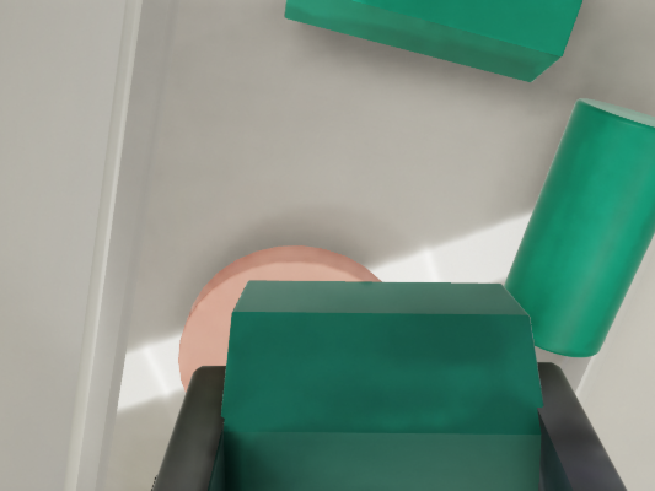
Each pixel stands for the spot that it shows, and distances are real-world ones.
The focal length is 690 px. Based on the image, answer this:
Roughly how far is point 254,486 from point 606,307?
0.381 ft

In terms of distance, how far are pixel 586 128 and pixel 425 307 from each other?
8.8 cm

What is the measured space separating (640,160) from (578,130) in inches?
0.63

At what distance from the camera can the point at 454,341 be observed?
90 millimetres

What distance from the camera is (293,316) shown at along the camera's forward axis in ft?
0.30

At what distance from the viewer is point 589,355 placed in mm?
177

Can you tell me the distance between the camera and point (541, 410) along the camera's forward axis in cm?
8.5

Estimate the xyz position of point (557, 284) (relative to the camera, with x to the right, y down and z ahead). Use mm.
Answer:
(56, 10, 169)

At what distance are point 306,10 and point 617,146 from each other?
7.6 centimetres

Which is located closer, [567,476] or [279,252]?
[567,476]

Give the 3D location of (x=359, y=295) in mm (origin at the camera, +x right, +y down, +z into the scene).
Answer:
(5, 7, 101)

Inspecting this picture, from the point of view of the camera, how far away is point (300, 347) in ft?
0.29

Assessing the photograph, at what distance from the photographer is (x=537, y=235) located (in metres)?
0.17

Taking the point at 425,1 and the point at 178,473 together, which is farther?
the point at 425,1

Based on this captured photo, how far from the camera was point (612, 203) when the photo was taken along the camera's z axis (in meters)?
0.16

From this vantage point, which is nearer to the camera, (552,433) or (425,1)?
(552,433)

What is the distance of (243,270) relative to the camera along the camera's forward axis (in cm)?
18.5
